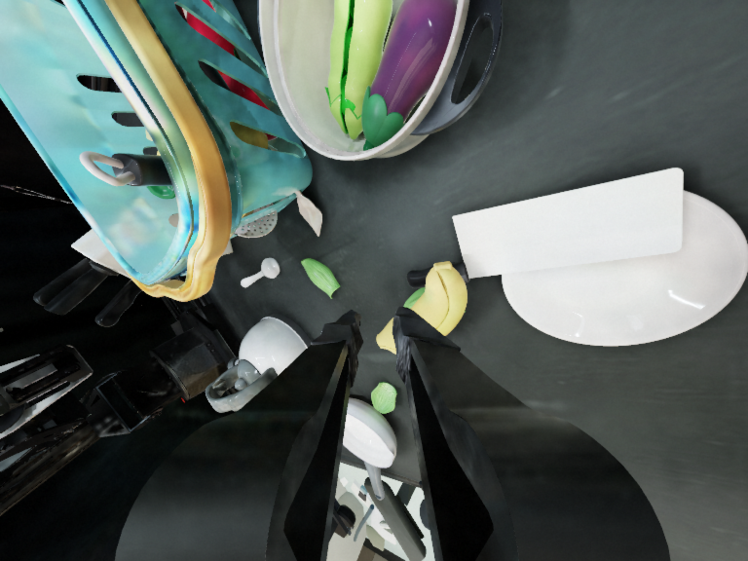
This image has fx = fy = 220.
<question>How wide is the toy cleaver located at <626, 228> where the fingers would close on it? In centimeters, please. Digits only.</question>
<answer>4</answer>
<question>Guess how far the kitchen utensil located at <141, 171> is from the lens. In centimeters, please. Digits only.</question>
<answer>9</answer>
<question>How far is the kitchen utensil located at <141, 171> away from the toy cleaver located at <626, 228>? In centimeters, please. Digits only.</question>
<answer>23</answer>
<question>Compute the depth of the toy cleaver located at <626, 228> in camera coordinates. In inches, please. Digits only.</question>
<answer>5</answer>
